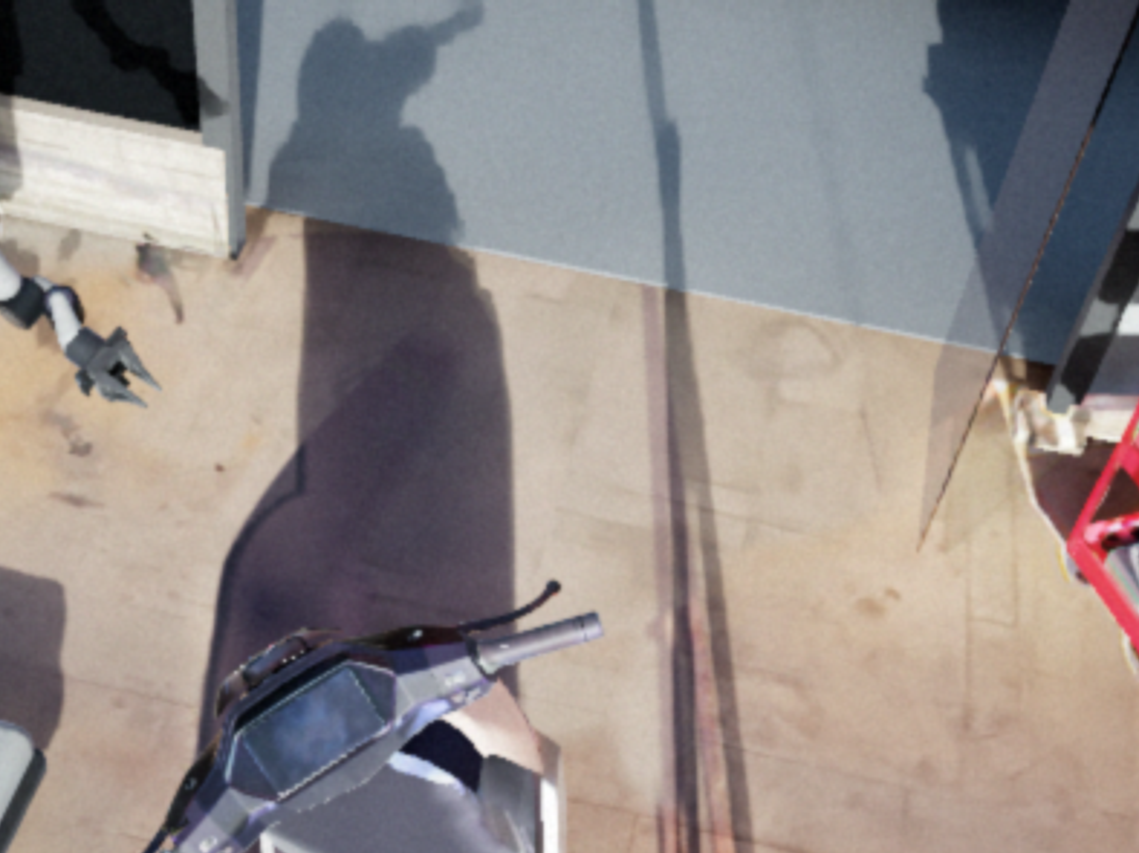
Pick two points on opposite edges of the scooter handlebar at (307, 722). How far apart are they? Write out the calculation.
Physical size ~ 17.7 cm
Edge pixels: (274, 672), (351, 789)
Size in the image = sqrt((351 - 274)**2 + (789 - 672)**2) = 140 px
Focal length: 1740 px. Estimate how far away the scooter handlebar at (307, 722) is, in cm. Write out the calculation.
Depth = focal length * physical size / size in the image = 1740 * 17.7 / 140 = 220.0 cm
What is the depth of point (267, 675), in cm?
212.7
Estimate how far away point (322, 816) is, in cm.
227.7
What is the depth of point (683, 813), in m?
3.260
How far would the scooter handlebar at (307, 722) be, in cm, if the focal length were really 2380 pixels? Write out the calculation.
Depth = focal length * physical size / size in the image = 2380 * 17.7 / 140 = 300.9 cm
